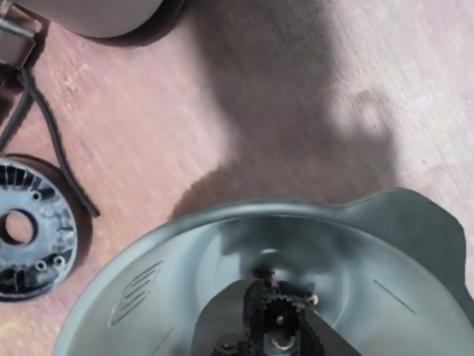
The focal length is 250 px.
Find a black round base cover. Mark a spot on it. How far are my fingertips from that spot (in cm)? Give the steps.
Where the fingertips would meet: pixel (280, 317), depth ≈ 13.5 cm
Black round base cover: pixel (9, 265), depth ≈ 19.0 cm
Forward = object depth - fingertip depth = 19.0 - 13.5 = 5.5 cm
Right of the fingertips ≈ -20.1 cm
Down from the fingertips ≈ -0.6 cm
Straight-line distance = √(forward² + right² + down²) = √(5.5² + (-20.1)² + (-0.6)²) = 20.8 cm
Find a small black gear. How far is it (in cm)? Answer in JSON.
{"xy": [292, 315], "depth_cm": 13.1}
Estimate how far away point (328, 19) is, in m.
0.173
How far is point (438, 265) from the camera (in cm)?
9.1
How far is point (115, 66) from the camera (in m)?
0.177
